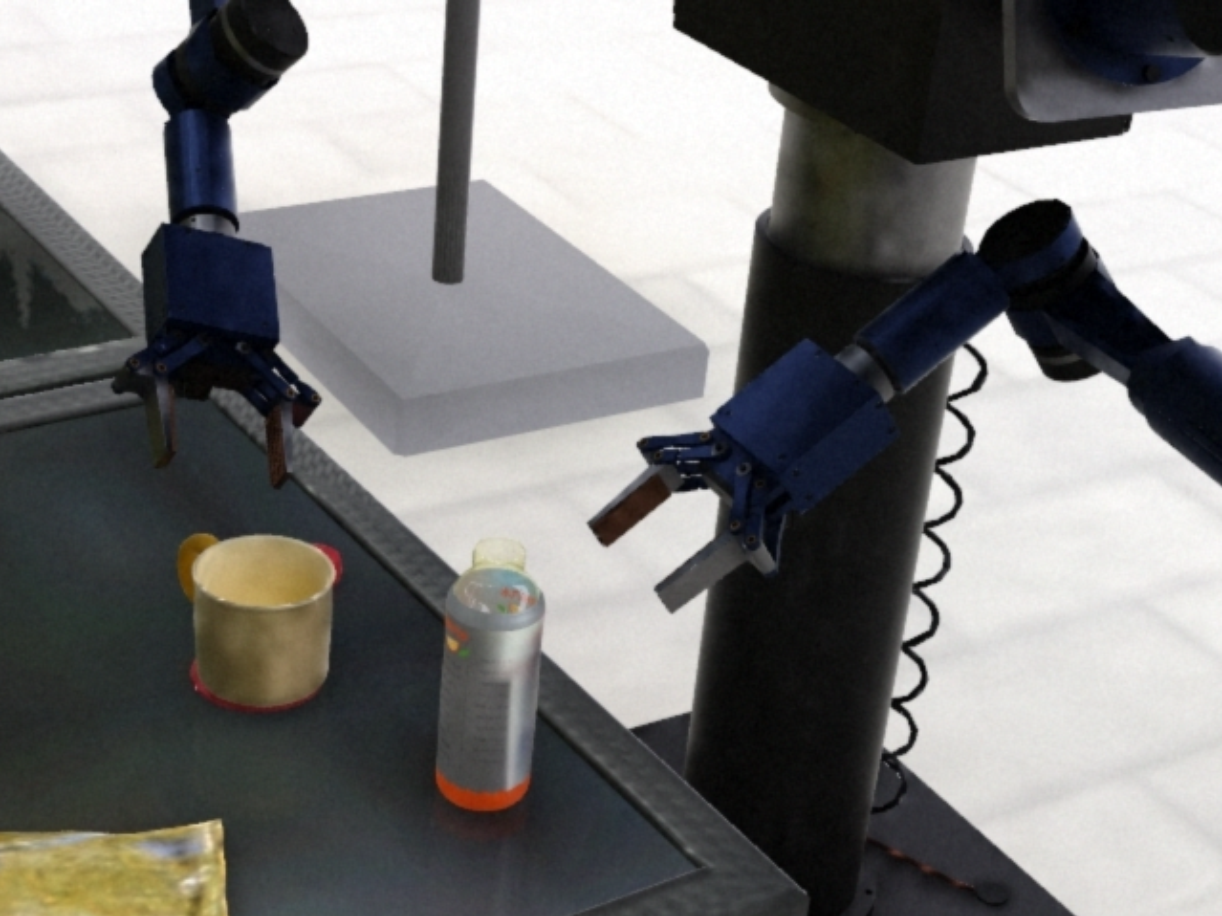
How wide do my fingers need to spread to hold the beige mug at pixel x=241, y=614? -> ~0.09 metres.
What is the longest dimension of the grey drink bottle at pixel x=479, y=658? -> ~0.17 metres.
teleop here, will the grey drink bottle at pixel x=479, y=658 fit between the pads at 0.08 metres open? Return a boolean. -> True
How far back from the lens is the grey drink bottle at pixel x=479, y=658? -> ~1.32 metres.
